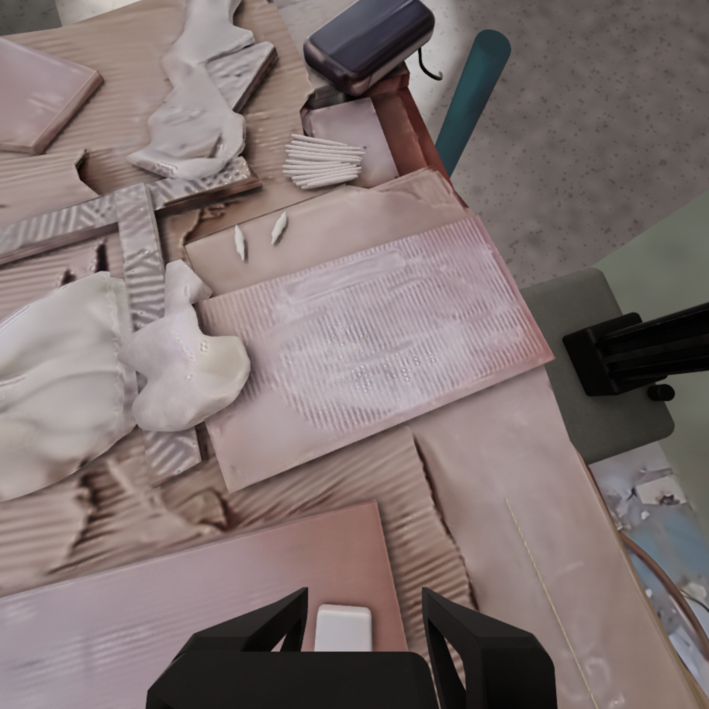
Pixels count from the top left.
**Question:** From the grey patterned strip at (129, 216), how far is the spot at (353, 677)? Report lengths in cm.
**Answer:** About 37.3 centimetres, straight-line.

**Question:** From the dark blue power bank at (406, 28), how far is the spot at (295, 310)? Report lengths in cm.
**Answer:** About 37.2 centimetres, straight-line.

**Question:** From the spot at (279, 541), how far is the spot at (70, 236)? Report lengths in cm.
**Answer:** About 34.4 centimetres, straight-line.

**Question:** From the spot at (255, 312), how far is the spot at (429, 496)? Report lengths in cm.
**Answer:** About 21.8 centimetres, straight-line.

